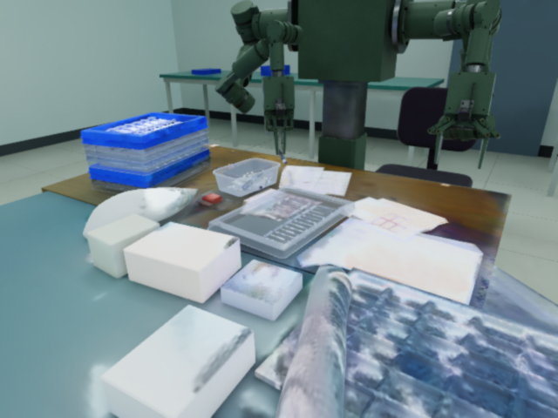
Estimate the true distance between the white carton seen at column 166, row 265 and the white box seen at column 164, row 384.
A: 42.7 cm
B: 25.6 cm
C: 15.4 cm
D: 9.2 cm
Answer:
B
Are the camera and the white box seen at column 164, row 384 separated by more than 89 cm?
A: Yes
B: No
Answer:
B
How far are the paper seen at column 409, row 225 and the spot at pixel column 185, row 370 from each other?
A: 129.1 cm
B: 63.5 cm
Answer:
B
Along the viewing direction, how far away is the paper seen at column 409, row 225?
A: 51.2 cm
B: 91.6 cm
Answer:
B
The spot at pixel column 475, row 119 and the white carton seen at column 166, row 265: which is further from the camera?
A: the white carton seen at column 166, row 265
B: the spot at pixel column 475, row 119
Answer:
B
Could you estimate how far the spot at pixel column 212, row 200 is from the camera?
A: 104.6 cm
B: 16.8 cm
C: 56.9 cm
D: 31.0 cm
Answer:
A
